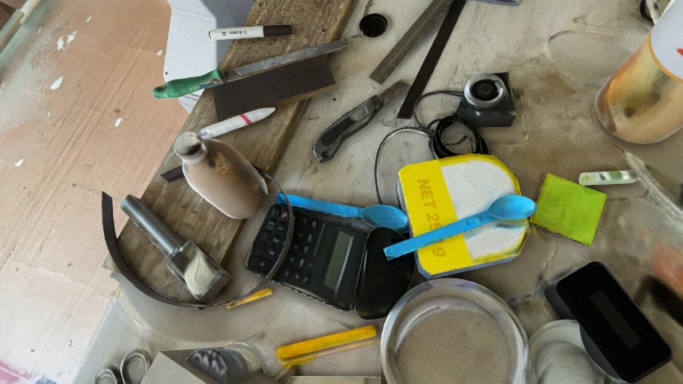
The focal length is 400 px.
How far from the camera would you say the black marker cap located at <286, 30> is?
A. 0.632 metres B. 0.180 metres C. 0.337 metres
A. 0.632 metres
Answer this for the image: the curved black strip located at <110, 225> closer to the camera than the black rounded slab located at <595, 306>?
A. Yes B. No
B. No
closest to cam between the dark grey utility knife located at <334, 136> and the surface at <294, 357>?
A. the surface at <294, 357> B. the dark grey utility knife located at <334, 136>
A. the surface at <294, 357>
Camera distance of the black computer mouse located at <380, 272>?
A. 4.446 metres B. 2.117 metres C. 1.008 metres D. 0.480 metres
D. 0.480 metres
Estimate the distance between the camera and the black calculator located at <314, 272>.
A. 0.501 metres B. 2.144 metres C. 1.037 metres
A. 0.501 metres
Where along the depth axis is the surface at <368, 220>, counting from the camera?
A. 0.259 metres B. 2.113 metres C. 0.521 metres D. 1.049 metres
C. 0.521 metres
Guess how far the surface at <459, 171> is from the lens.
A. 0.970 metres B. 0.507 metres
B. 0.507 metres
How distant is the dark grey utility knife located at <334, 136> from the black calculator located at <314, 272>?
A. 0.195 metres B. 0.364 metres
A. 0.195 metres
